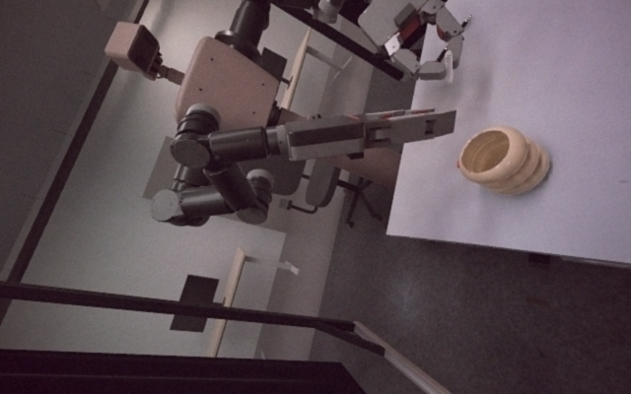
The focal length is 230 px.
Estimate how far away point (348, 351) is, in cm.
162.0
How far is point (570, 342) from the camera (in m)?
0.720
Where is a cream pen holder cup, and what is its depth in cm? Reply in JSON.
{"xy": [496, 155], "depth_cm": 46.6}
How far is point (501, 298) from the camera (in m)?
0.912
